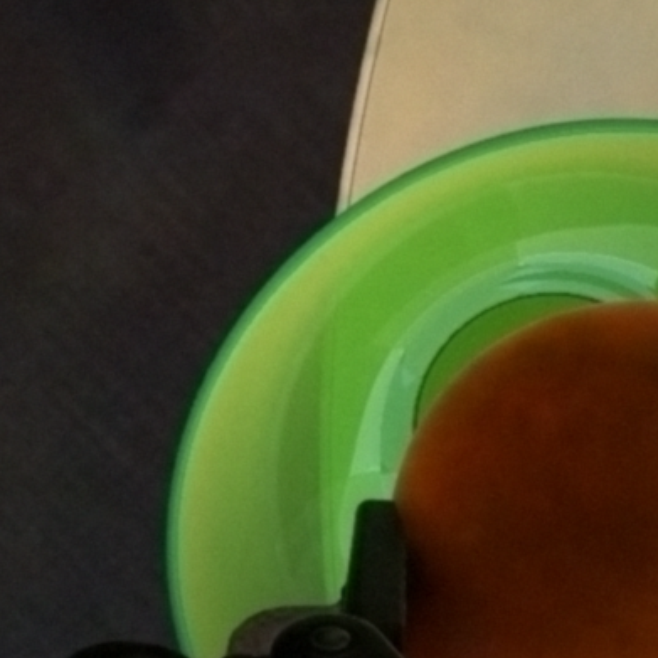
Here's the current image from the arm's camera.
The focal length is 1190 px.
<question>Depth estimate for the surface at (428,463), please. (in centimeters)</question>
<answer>15.0 cm</answer>
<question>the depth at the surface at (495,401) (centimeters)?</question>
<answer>14.5 cm</answer>
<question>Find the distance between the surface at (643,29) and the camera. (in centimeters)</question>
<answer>26.1 cm</answer>
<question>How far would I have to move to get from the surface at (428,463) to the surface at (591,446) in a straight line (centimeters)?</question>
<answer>2.4 cm</answer>
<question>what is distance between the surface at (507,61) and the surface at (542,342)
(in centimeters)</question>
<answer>13.1 cm</answer>
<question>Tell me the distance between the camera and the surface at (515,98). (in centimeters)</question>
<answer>26.7 cm</answer>
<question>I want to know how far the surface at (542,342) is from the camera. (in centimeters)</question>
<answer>15.0 cm</answer>
